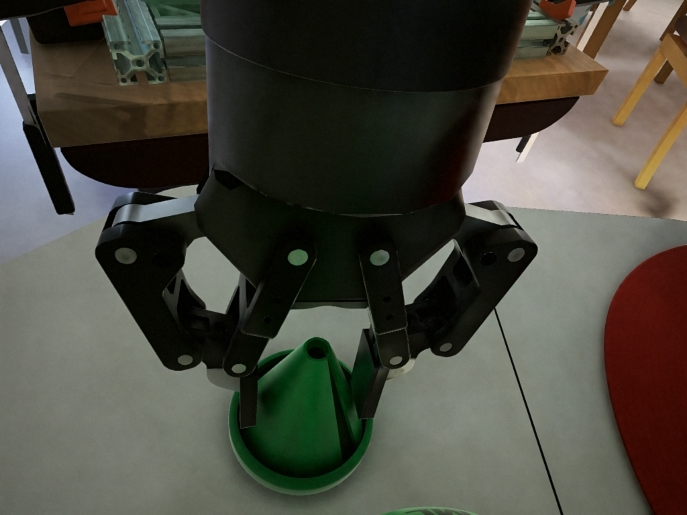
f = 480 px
How much distance separates the camera from the dining chair at 682,72? (Unit: inches) Digits only. 64.6
how far apart the dining chair at 682,72 and the spot at pixel 262,127
(Unit: inches) Digits only. 80.1
Find the distance between the spot at pixel 301,112 and the camera. (Unit: inches) Digits only. 3.8
What's the depth to the spot at pixel 316,169? (Unit: inches) Digits only. 4.1
How far away does the spot at pixel 168,251 sit from the point where this was shot? (Unit: inches) Digits only. 5.4
Say how far the spot at pixel 316,169 is from the spot at pixel 280,282. (Unit: inches) Digits only. 2.0
From the camera's point of view, is the spot at pixel 262,127 more than 2 inches away? (Y/N) Y.
